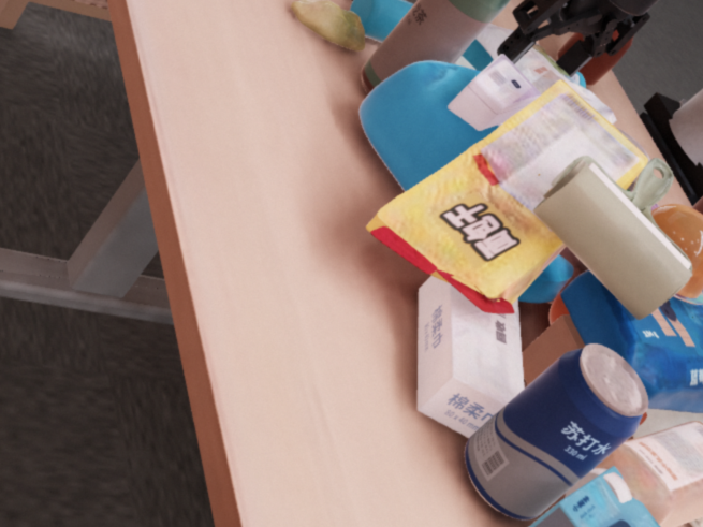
- Straight-line distance, the yellow snack bag at 473,231 to the blue drink can at 568,430? Answer in mm. Reply in plain English.
- From the yellow snack bag at 473,231 to the blue drink can at 568,430 it is 175 millimeters.
- Roughly how far is the spot at pixel 476,266 from the spot at pixel 185,74 in the actual scene? Answer in mm. Reply in plain English.
- In the real scene, the spot at pixel 476,266 and the spot at pixel 185,74 are separated by 268 millimeters, point to point.
- How far into the scene is the blue drink can at 568,430, counting from the camera? Answer in mm. Reply in plain English.
- The blue drink can at 568,430 sits 729 millimeters from the camera.
- I want to know how far the spot at pixel 476,266 is from the camera. Answer in mm. Reply in plain English.
- The photo places the spot at pixel 476,266 at a depth of 836 millimeters.
- Guess how far the spot at pixel 324,284 is from the lens. Answer in mm. Reply in plain English.
- The spot at pixel 324,284 appears at a camera distance of 836 millimeters.
